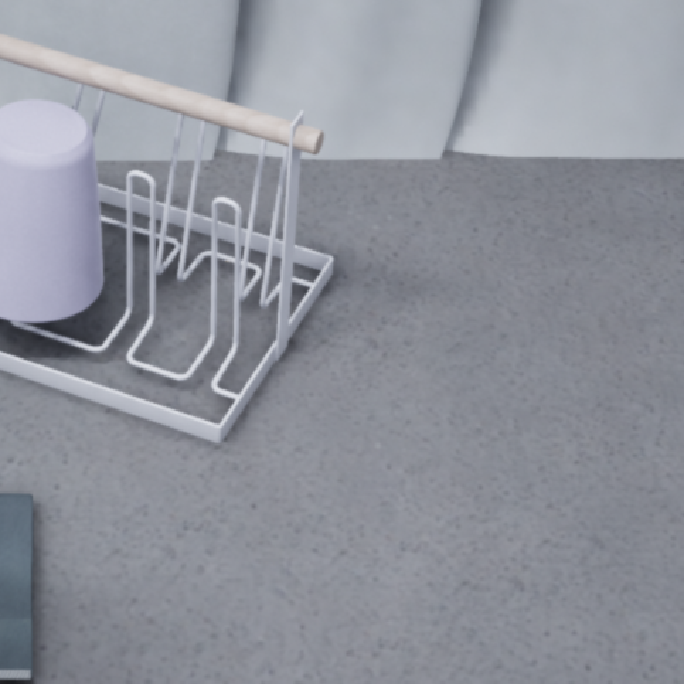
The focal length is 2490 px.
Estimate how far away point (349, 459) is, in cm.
137.7
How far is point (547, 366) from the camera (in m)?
1.446
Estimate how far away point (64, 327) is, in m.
1.445
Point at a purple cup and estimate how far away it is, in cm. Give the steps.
Position in the image: (46, 245)
Opposite edges: (29, 99), (29, 322)
Size in pixels = 322 - 99 = 223 px
Actual size ≈ 12.4 cm
Depth = focal length * actual size / size in pixels = 2490 * 12.4 / 223 = 138.5 cm
